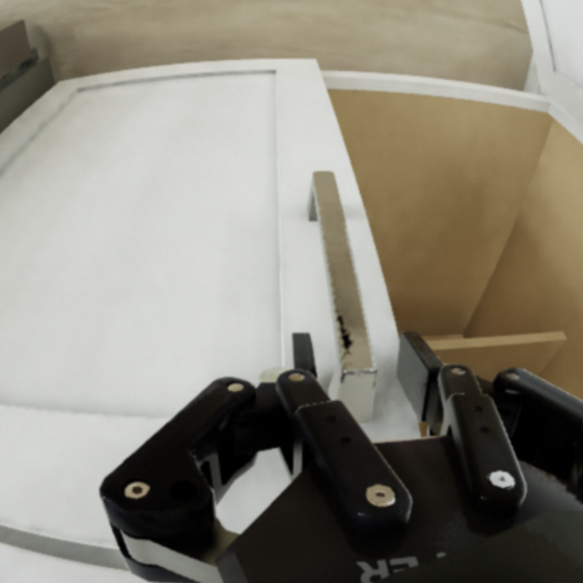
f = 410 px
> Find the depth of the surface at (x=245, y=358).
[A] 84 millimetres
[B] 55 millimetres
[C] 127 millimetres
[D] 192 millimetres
[D] 192 millimetres
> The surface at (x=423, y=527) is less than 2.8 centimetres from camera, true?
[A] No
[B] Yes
[A] No
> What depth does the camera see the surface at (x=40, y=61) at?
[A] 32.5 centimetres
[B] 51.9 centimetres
[B] 51.9 centimetres
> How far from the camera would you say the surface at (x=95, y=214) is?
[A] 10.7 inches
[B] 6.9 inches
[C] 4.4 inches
[A] 10.7 inches
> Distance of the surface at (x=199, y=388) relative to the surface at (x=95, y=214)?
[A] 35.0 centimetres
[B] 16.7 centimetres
[B] 16.7 centimetres
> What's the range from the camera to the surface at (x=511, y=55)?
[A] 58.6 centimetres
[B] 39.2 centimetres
[A] 58.6 centimetres
